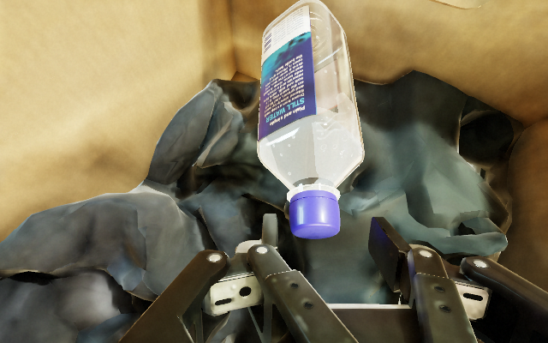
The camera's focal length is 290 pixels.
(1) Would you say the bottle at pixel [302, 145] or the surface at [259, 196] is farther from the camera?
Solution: surface at [259, 196]
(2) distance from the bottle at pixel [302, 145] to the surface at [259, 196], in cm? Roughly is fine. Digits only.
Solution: 7
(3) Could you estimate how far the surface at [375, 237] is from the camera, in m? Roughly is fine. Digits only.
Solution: 0.15
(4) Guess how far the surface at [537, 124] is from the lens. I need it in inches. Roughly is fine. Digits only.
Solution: 10
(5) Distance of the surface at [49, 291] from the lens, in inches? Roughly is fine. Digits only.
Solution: 8
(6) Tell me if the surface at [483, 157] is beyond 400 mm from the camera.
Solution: No.
